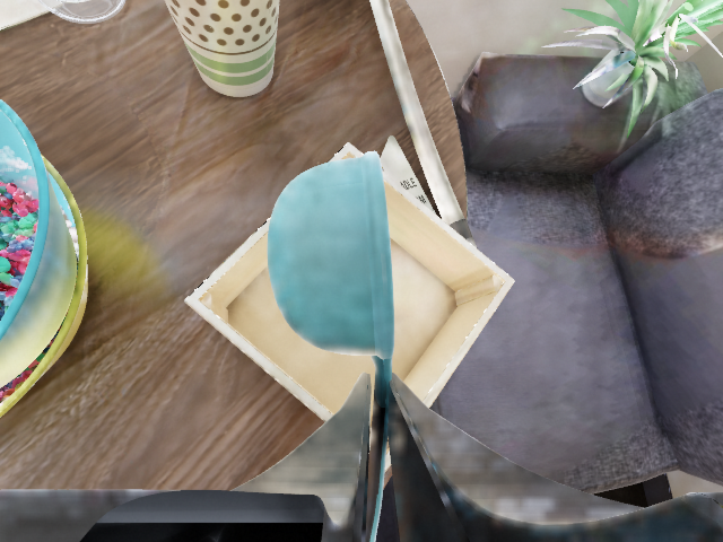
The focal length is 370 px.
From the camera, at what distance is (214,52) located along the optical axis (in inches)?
9.68

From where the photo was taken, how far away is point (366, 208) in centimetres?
8.9

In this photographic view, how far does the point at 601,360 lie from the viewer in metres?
1.004

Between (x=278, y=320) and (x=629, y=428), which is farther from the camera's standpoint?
(x=629, y=428)

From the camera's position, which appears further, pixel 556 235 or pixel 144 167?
pixel 556 235

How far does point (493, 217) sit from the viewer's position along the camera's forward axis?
1061 mm

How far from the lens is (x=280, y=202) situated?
9.9 centimetres

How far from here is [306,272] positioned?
90 mm

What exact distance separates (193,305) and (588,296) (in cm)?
111.7

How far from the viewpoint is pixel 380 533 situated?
1143 mm

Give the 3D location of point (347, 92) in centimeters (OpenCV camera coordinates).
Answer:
(-1.2, -15.0, 31.3)

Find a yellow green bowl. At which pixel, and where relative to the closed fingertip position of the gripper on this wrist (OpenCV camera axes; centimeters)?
(80, 290), offset (-13.7, -2.8, 5.1)

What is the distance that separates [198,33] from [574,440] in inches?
43.95

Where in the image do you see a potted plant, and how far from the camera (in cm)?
(623, 71), 89.1 cm

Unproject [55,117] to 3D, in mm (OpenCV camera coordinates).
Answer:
(-215, -108, 264)

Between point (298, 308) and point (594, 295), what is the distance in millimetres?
1168

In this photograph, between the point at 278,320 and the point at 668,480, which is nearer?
the point at 278,320

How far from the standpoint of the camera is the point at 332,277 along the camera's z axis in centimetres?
8.8

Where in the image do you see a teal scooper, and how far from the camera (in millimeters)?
[315, 282], 90 millimeters

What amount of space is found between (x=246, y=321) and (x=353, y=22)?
0.911 ft
